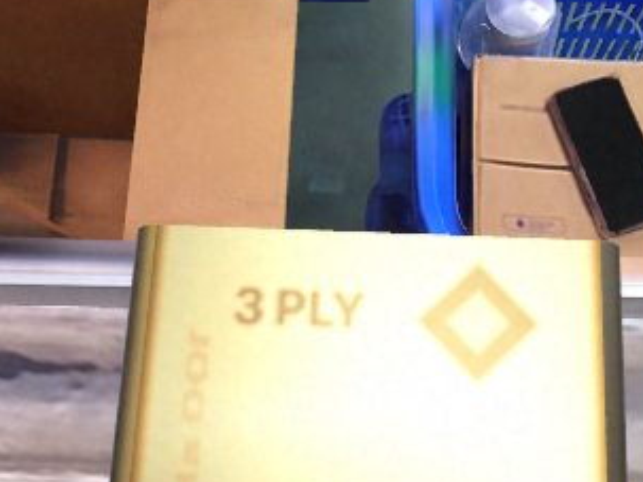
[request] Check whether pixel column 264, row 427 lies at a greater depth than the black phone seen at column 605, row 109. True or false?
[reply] False.
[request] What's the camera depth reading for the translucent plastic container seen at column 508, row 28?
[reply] 23.1 inches.
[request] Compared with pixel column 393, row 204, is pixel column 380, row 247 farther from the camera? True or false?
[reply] False.
